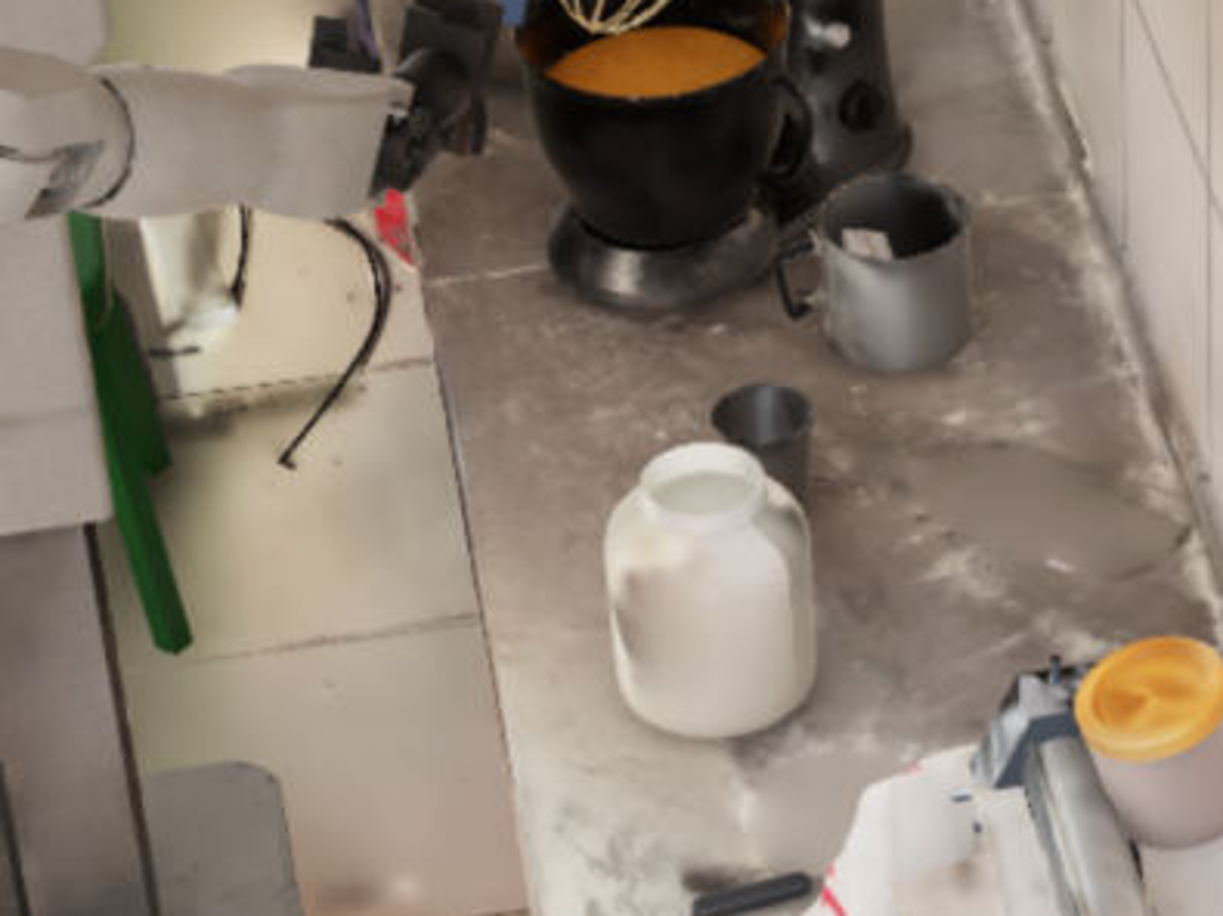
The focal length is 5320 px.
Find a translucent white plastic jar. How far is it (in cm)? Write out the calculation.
Position in the image: (704, 611)
Edge pixels: (702, 442), (716, 735)
Span in pixels = √((716 − 702)² + (735 − 442)²) = 293 px
Real span ≈ 21.8 cm
Depth = focal length × real span / span in pixels = 5320 × 21.8 / 293 = 395.8 cm
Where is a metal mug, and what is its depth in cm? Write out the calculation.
Position in the image: (933, 304)
Edge pixels: (774, 273), (971, 273)
Span in pixels = 971 − 774 = 197 px
Real span ≈ 16.1 cm
Depth = focal length × real span / span in pixels = 5320 × 16.1 / 197 = 434.8 cm
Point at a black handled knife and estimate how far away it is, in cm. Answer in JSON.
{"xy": [716, 911], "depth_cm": 381.7}
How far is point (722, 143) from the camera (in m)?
4.31
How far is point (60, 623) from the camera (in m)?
4.50
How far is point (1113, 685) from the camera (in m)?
3.54
